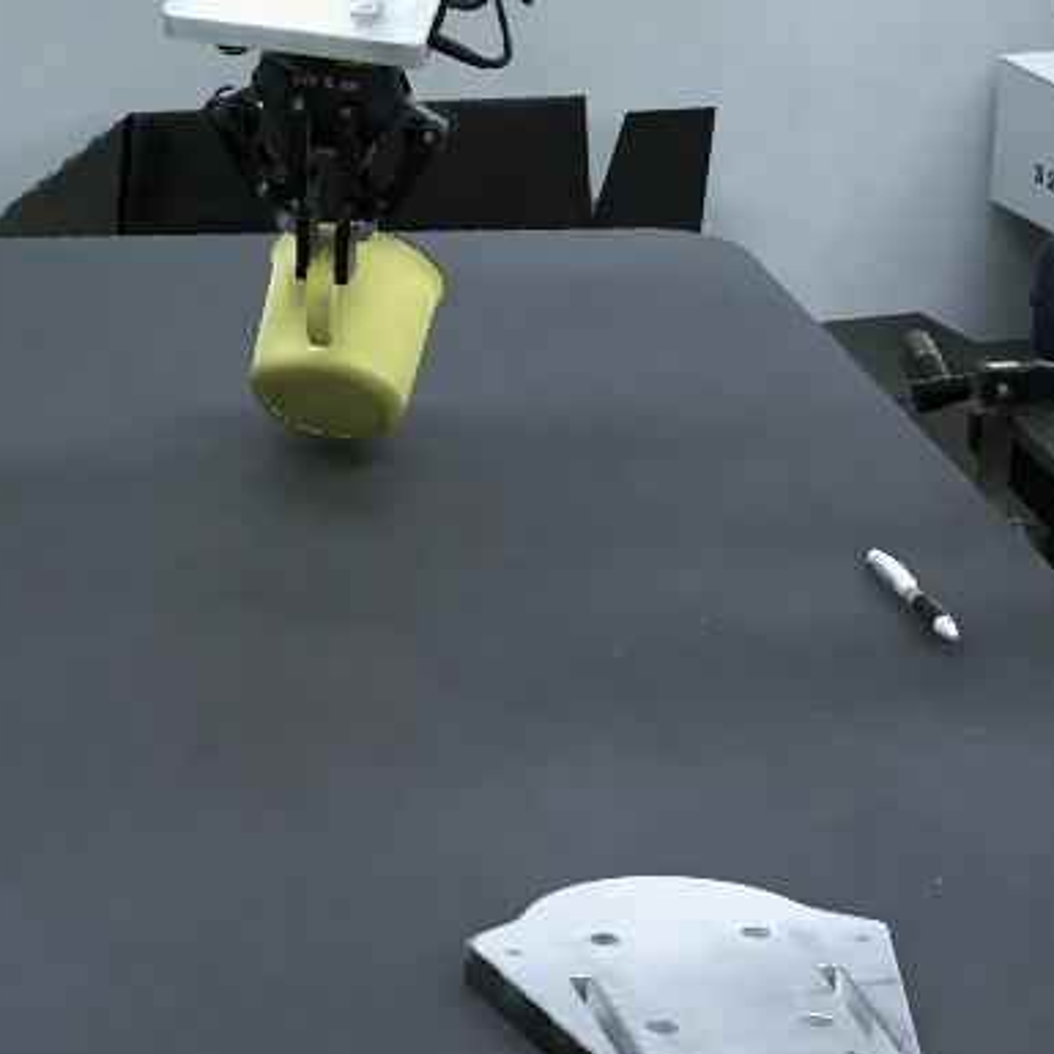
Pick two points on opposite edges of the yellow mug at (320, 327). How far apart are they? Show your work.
Real span: about 8.8 cm
Endpoints: (263, 317), (424, 345)
Apparent span = sqrt((424 - 263)^2 + (345 - 317)^2) = 163 px
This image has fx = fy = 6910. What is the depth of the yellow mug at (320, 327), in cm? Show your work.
Distance = focal length * real span / apparent span = 6910 * 8.8 / 163 = 373.1 cm
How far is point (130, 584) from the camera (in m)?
3.520
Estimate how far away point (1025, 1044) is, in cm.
302.1
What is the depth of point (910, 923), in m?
3.147
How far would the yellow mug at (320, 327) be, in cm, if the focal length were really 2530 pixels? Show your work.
Distance = focal length * real span / apparent span = 2530 * 8.8 / 163 = 136.6 cm
